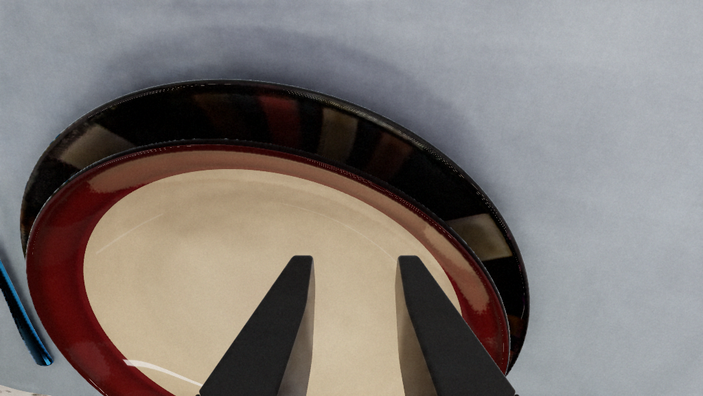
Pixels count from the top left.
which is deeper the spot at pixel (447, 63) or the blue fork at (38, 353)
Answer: The blue fork at (38, 353).
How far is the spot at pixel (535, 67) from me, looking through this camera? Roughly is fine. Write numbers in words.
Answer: Fifteen centimetres.
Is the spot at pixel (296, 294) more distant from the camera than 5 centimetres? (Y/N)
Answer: Y.
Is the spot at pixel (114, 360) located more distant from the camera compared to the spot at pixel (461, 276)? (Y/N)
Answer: Y.
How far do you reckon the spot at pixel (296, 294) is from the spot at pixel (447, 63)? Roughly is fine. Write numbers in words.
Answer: Eleven centimetres.
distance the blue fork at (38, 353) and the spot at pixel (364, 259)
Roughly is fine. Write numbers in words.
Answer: Twenty-four centimetres.
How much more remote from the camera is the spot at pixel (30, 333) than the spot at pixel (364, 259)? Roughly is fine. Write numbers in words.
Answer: Eight centimetres.
